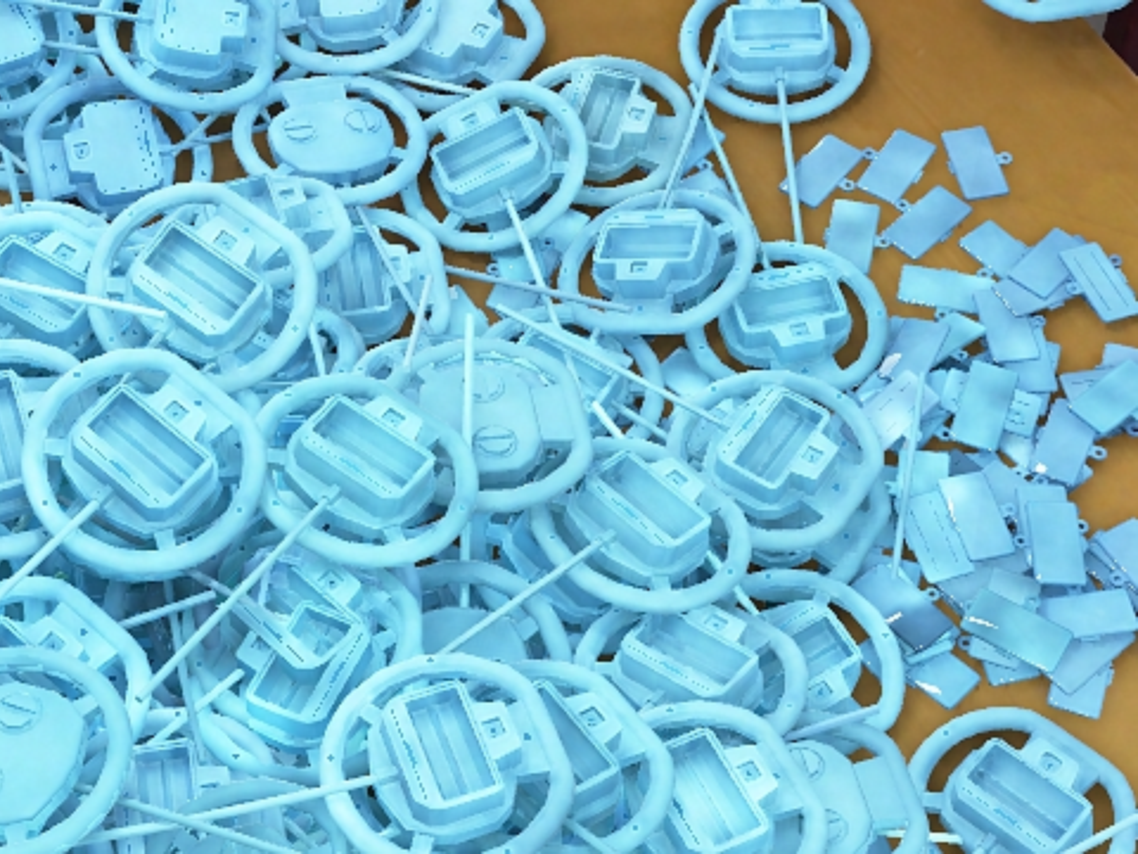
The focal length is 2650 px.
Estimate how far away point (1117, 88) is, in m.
1.468
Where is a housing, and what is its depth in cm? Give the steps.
Position in the image: (221, 257)
Opposite edges: (114, 219), (300, 343)
Size in the image = sqrt((300 - 114)**2 + (343 - 219)**2) = 224 px
Actual size ~ 10.5 cm
Depth = focal length * actual size / size in the image = 2650 * 10.5 / 224 = 124.2 cm
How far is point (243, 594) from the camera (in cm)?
111.5
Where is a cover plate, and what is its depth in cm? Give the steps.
Position in the image: (1020, 340)
Opposite edges: (984, 326), (1045, 326)
Size in the image = 1045 - 984 = 61 px
Actual size ~ 3.1 cm
Depth = focal length * actual size / size in the image = 2650 * 3.1 / 61 = 134.7 cm
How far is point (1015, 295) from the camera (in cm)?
137.6
